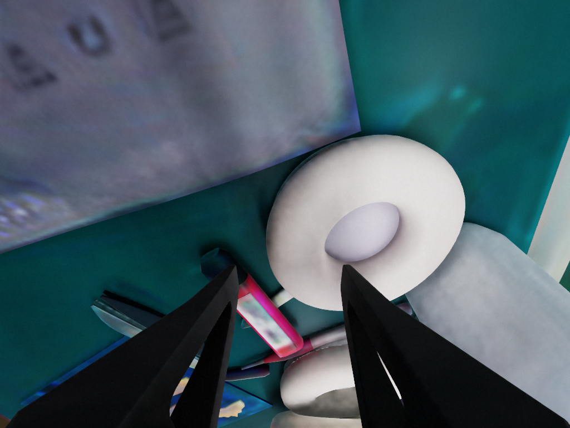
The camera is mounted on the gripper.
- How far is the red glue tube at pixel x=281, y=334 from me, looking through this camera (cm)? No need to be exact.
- Somewhere near 16 centimetres.
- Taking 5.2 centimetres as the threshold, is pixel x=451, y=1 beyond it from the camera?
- Yes.
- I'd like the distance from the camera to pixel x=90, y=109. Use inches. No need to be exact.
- Somewhere near 3 inches.
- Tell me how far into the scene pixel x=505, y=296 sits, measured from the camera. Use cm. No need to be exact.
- Somewhere near 12 centimetres.
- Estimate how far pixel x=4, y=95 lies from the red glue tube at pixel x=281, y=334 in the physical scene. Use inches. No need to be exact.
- Around 6 inches.
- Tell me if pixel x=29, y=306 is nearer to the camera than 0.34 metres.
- Yes.
